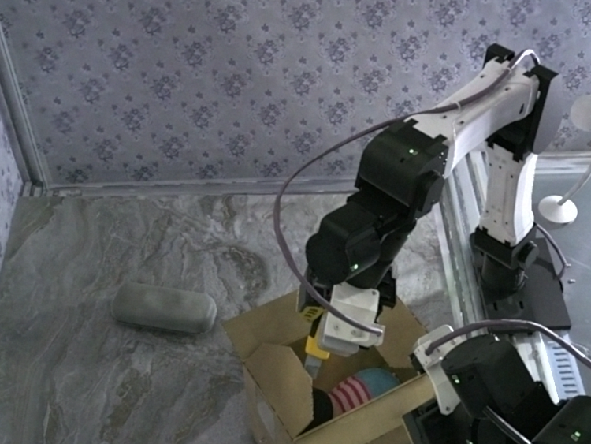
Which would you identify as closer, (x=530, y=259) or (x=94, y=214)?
(x=530, y=259)

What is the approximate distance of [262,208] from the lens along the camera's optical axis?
1.56 m

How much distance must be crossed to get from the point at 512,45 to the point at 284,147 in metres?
0.43

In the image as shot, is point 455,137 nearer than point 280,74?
Yes

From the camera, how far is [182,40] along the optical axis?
1.47m

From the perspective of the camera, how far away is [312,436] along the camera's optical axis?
1066 millimetres

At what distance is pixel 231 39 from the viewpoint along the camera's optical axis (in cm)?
146.7

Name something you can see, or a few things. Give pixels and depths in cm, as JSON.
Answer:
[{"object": "small desk lamp", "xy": [588, 115], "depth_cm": 137.5}, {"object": "grey oblong case", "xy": [202, 309], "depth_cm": 136.2}]

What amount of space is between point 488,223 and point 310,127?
1.446ft

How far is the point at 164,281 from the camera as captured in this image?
1.45 m

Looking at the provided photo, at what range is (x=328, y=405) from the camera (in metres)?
1.17

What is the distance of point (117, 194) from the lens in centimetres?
165.1

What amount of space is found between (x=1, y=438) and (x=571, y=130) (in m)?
1.07

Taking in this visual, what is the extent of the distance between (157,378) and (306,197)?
0.43m

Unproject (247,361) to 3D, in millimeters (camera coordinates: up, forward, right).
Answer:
(-174, 1140, -59)

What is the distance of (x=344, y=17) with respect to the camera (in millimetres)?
1445

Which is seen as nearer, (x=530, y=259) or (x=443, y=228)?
(x=530, y=259)

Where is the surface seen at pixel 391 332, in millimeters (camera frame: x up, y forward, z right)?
(-143, 1175, 124)
